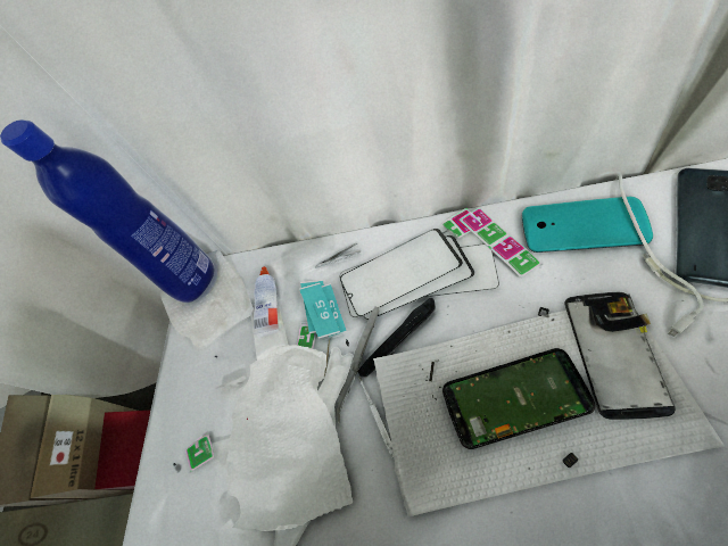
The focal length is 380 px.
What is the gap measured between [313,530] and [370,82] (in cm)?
45.5

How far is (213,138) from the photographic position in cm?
42.3

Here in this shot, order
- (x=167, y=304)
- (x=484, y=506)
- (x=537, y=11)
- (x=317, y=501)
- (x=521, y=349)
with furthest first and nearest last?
(x=167, y=304) > (x=521, y=349) > (x=317, y=501) > (x=484, y=506) > (x=537, y=11)

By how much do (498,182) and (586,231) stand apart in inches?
4.96

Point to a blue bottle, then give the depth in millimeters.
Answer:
(174, 266), 503 millimeters

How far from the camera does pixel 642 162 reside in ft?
1.606

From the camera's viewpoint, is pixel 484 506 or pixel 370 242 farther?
pixel 370 242

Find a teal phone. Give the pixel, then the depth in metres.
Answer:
(545, 232), 0.479 metres

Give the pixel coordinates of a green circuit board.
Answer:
[499,405]

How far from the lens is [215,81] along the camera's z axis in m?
0.362

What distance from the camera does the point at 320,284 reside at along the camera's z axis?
1.704 ft

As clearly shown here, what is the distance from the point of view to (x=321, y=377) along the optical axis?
17.67 inches

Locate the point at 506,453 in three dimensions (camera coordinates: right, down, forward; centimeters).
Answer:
(14.4, 18.2, 37.9)

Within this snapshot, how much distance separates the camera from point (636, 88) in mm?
409

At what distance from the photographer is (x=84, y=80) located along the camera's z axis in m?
0.346

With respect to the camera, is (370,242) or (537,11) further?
(370,242)

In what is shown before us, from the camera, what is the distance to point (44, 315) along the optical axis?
691mm

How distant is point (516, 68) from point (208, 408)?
1.708 feet

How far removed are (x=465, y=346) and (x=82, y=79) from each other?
0.469 m

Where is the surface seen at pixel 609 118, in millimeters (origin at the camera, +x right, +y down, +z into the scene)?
(281, -177, 432)

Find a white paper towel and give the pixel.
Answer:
(265,471)
